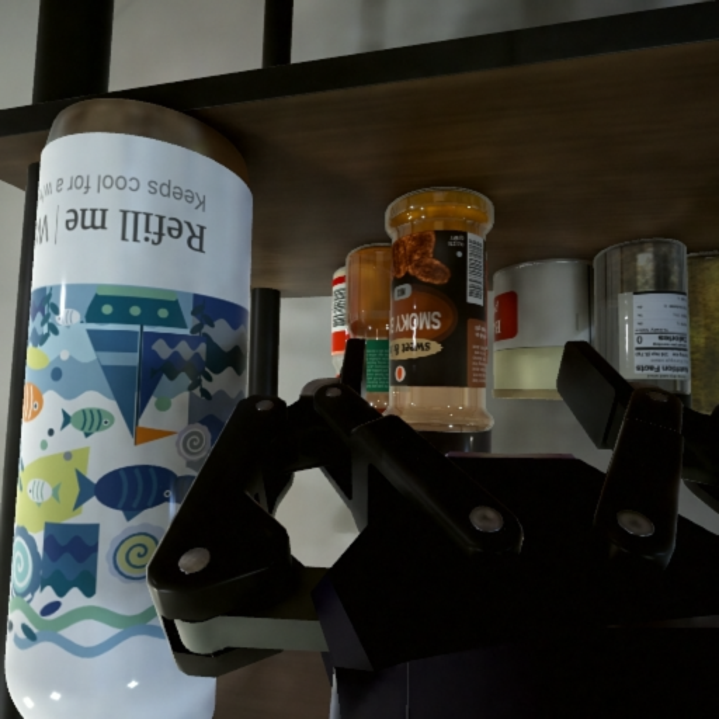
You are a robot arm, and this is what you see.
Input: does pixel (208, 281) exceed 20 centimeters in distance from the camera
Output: no
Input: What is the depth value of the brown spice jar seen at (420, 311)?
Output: 20.1 centimeters
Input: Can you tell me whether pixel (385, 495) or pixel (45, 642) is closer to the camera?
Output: pixel (385, 495)
